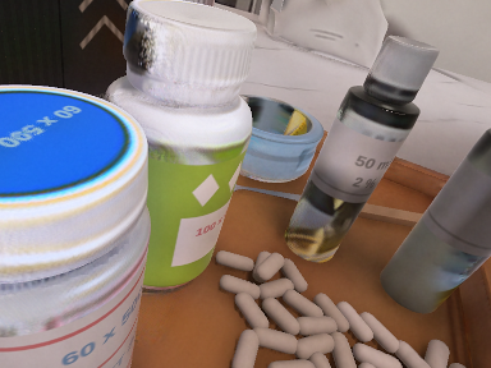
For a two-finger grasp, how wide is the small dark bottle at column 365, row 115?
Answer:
Roughly 28 mm.
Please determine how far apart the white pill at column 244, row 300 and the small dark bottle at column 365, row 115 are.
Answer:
Roughly 90 mm.
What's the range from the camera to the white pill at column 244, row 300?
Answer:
Roughly 145 mm.
